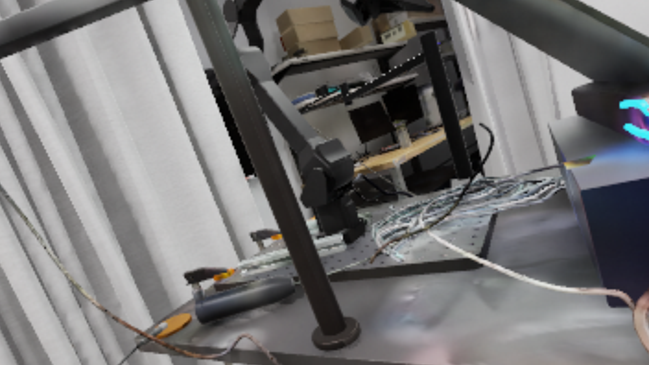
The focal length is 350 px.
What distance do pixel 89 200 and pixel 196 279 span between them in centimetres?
45.0

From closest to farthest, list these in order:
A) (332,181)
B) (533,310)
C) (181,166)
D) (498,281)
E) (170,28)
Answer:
(533,310) → (498,281) → (332,181) → (181,166) → (170,28)

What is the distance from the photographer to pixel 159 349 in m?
0.470

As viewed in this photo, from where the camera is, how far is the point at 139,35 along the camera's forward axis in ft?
3.633

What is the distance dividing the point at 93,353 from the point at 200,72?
100.4cm

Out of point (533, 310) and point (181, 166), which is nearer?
point (533, 310)

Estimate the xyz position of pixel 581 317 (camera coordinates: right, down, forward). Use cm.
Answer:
(18.1, 10.4, 29.3)

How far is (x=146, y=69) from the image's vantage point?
1.108 meters

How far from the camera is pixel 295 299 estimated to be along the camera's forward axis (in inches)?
18.83

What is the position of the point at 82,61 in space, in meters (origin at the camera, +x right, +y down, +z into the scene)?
(-0.728, -0.356, 0.954)

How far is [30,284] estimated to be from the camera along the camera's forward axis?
0.674 metres

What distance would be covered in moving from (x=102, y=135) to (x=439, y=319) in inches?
41.19

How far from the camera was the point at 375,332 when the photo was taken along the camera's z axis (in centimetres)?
34.3

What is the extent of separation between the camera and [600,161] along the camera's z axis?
34.3cm

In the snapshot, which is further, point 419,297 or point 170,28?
point 170,28

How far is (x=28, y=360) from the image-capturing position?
68.6 cm

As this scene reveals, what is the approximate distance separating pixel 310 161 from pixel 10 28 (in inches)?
16.19
